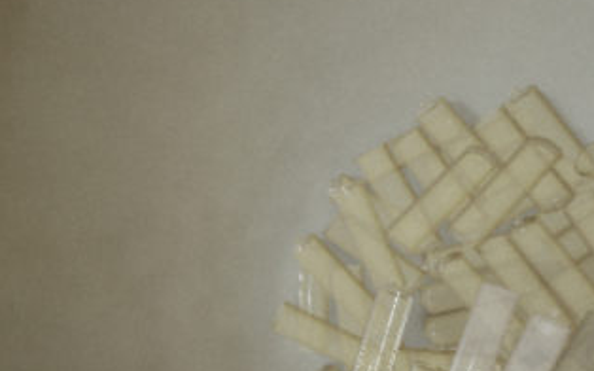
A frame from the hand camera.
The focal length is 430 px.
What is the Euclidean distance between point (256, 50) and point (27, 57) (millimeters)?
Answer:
77
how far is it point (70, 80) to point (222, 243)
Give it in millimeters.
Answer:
86
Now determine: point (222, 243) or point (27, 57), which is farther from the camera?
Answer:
point (222, 243)
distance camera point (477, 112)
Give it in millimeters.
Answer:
220
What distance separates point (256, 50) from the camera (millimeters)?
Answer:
157
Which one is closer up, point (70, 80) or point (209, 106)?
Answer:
point (70, 80)
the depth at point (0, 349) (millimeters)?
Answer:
108
